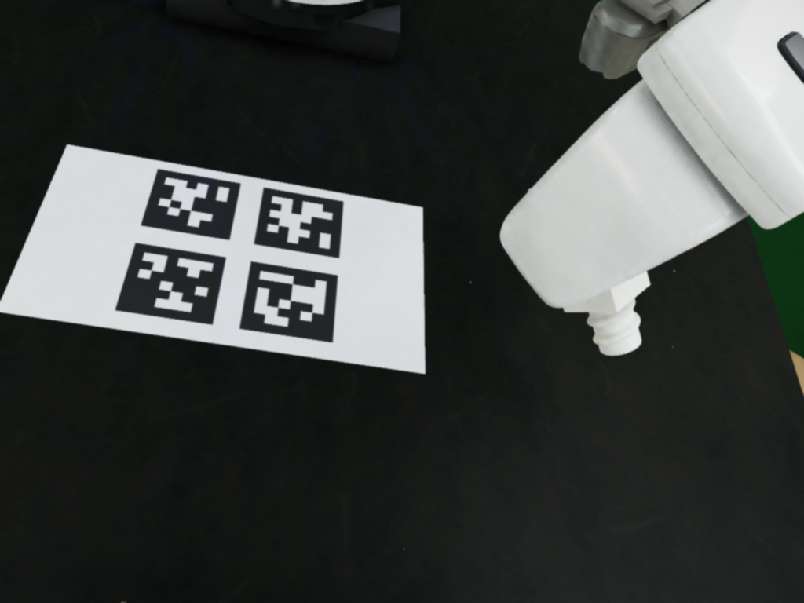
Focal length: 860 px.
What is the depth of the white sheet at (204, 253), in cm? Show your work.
Real size ≈ 21.0 cm
Endpoints: (31, 228), (423, 285)
Size in the image = √((423 - 31)² + (285 - 228)²) = 396 px
Depth = focal length · real size / size in the image = 860 · 21.0 / 396 = 45.6 cm
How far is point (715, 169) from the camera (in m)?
0.25
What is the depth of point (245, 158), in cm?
52.4
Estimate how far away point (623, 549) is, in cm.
40.4
